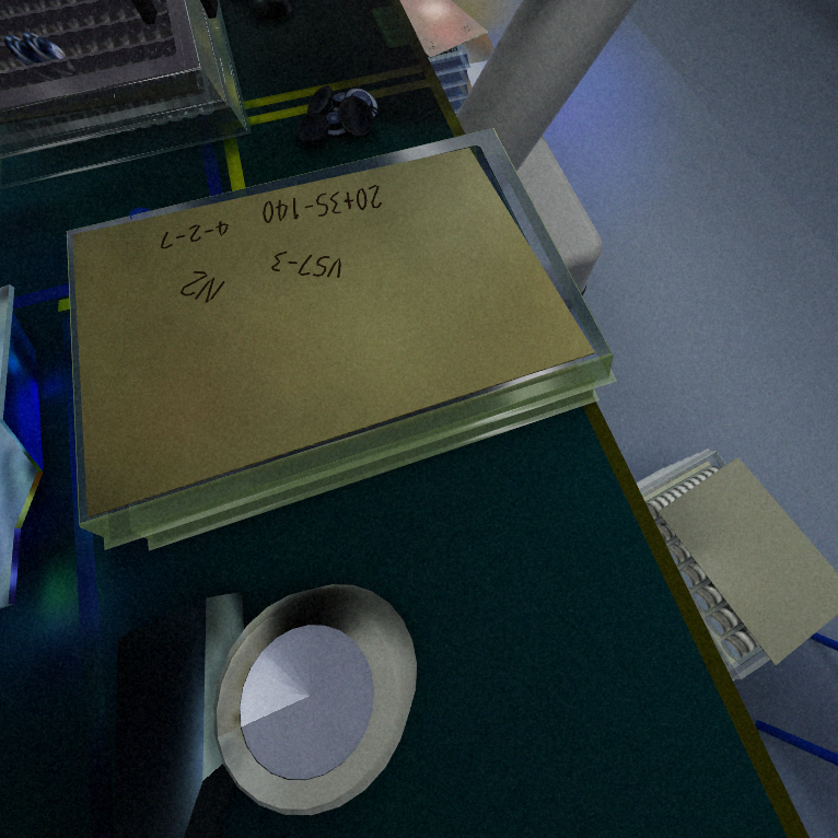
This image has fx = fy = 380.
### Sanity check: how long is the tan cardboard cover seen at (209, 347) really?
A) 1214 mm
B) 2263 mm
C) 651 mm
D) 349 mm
D

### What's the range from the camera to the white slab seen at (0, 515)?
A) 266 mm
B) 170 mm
A

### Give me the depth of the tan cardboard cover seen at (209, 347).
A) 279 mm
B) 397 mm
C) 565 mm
A

